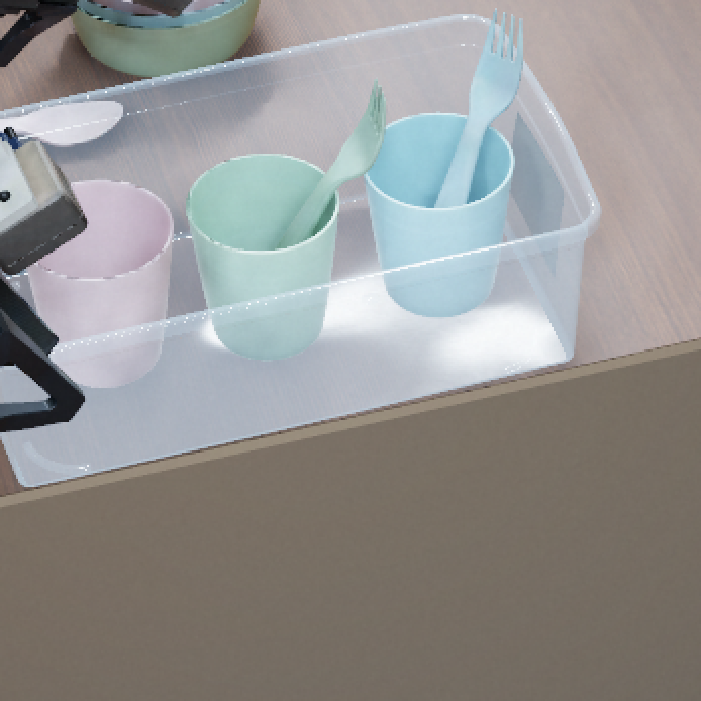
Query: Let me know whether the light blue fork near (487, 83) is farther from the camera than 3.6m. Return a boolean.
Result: false
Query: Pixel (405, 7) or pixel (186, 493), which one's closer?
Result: pixel (186, 493)
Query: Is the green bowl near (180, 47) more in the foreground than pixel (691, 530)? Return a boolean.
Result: false
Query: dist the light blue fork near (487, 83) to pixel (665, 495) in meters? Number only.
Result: 0.99
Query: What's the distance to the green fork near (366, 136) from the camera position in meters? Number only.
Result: 2.01
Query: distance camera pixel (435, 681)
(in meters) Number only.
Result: 1.10
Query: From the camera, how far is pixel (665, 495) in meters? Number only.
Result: 1.08
